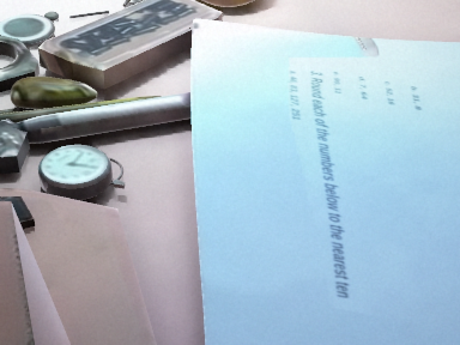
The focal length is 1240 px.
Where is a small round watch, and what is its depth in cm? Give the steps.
Location: (61, 175)
Edges: (38, 172), (112, 172)
Span in the image = 112 - 38 = 74 px
Actual span ≈ 2.4 cm
Depth = focal length * actual span / span in the image = 1240 * 2.4 / 74 = 40.2 cm
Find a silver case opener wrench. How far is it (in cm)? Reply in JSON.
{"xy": [95, 117], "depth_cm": 43.8}
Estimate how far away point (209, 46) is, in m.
0.469
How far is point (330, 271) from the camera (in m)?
0.378
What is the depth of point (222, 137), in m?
0.425
